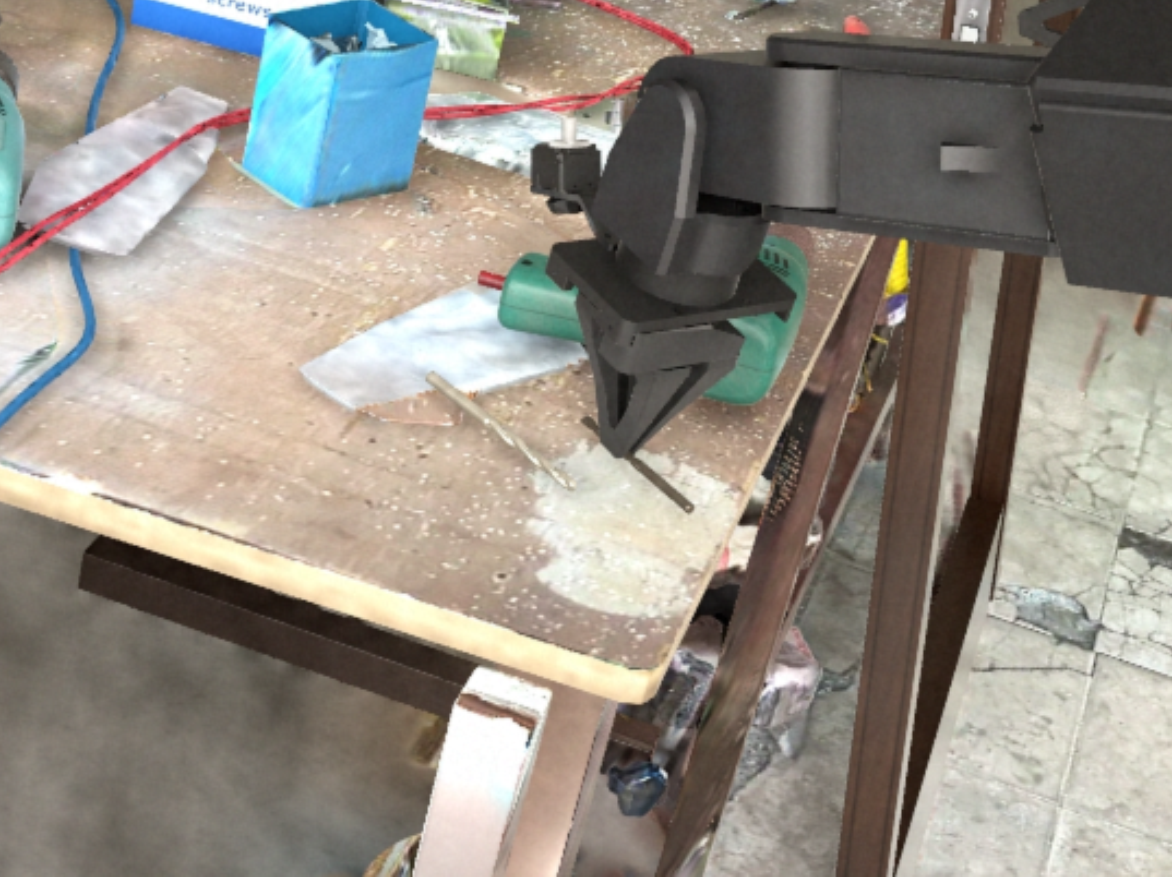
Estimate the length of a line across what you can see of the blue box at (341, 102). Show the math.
Actual size ≈ 9.3 cm
Edges: (255, 88), (422, 117)
Size in the image = √((422 - 255)² + (117 - 88)²) = 169 px
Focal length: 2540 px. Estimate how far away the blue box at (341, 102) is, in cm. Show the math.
Depth = focal length × actual size / size in the image = 2540 × 9.3 / 169 = 139.8 cm
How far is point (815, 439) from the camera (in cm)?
200.0
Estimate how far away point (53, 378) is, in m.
1.16
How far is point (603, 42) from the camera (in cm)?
170.2
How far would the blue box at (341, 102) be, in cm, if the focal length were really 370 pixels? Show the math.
Depth = focal length × actual size / size in the image = 370 × 9.3 / 169 = 20.4 cm
